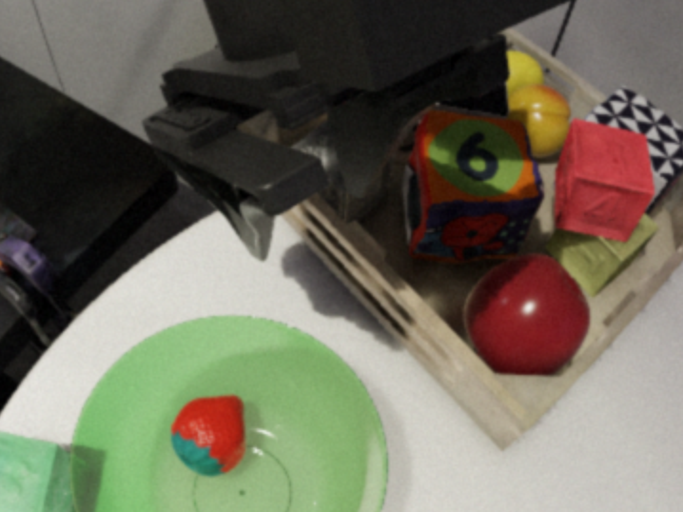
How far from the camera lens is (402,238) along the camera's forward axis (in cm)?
42.6

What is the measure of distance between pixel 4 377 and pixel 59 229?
461mm

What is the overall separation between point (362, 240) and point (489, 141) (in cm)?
10.9

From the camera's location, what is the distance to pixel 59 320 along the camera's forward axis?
505 mm

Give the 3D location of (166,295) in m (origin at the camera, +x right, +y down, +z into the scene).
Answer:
(-0.122, 0.027, 0.394)

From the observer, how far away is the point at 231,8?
0.566 ft

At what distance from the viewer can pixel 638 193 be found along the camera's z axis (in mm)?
332

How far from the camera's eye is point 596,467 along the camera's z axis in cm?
33.9

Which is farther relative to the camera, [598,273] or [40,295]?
[40,295]

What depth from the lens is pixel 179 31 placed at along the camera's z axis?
49.89 inches

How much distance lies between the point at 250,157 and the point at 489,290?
19.8 centimetres

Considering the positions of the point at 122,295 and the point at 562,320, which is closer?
the point at 562,320

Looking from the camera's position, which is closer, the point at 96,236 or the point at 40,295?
the point at 40,295

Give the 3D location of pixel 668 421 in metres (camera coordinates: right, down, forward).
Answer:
(0.233, 0.116, 0.357)

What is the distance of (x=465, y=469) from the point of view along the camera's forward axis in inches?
13.29

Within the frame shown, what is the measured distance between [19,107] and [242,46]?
55.5 cm

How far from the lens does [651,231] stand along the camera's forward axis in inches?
14.82
